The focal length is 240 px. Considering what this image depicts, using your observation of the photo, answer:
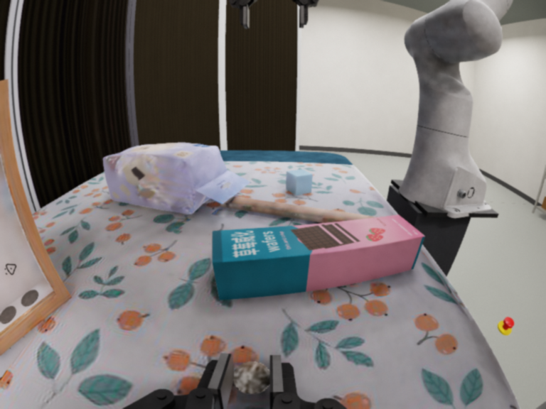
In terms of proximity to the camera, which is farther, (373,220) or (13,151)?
(373,220)

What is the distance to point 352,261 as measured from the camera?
0.671 ft

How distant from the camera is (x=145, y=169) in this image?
34.0 cm

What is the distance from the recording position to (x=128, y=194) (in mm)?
371

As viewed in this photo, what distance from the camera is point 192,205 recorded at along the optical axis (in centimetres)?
34.4

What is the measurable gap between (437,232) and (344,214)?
22.8 centimetres

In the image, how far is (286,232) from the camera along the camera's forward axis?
0.23 metres

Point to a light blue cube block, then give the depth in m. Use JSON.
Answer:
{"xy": [301, 185], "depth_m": 0.419}

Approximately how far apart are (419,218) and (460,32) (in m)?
0.32

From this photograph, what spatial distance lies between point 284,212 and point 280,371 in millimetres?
243

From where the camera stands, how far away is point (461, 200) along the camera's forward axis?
0.36 m

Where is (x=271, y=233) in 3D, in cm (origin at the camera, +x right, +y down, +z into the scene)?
(-0.1, 2.7, 22.2)

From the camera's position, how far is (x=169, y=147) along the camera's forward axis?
0.37 metres

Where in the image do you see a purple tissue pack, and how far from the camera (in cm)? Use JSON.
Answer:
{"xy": [171, 175], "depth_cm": 33.2}

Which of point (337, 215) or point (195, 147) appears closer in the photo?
point (337, 215)

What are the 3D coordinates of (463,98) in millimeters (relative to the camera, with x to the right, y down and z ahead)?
(325, -181, 289)

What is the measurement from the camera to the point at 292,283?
20.4 cm

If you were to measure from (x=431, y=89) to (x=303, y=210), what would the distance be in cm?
31.3

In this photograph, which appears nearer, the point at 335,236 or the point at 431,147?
the point at 335,236
